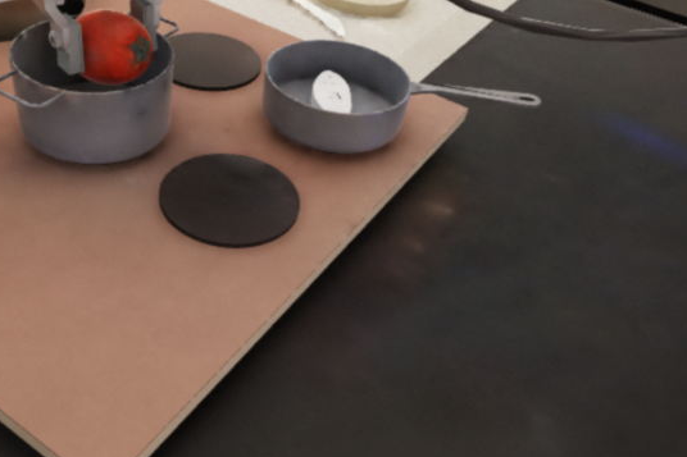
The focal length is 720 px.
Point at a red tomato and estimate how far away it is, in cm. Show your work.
Pixel: (121, 62)
Opposite edges: (111, 10), (117, 84)
Size in pixels = sqrt((117 - 111)^2 + (84 - 10)^2) = 74 px
Physical size ≈ 5.0 cm
Distance from the camera = focal length * physical size / size in pixels = 720 * 5.0 / 74 = 48.6 cm
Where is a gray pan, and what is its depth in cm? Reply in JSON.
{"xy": [300, 119], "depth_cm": 54.3}
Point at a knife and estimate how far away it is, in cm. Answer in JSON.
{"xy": [336, 27], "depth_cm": 80.7}
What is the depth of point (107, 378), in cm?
38.5
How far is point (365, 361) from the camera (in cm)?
46.5
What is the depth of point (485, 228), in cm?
58.0
